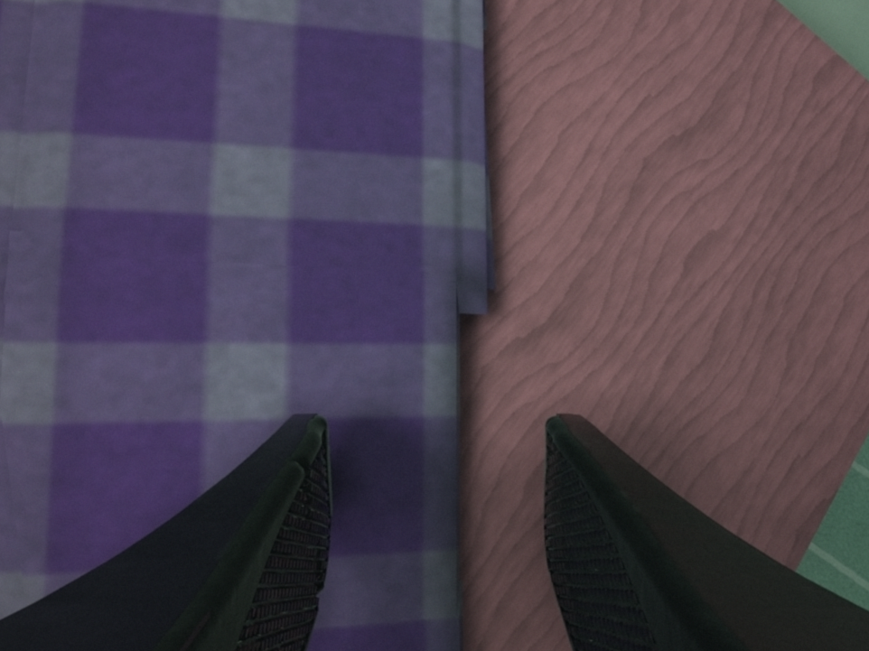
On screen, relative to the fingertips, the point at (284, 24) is higher.
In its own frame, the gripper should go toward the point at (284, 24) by 3 cm to the left and 7 cm up.
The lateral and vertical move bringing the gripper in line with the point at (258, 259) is 3 cm to the left and 3 cm up.
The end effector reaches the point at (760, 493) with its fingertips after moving 7 cm to the right, 3 cm down and 2 cm forward.
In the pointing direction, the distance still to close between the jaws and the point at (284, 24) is 4 cm.
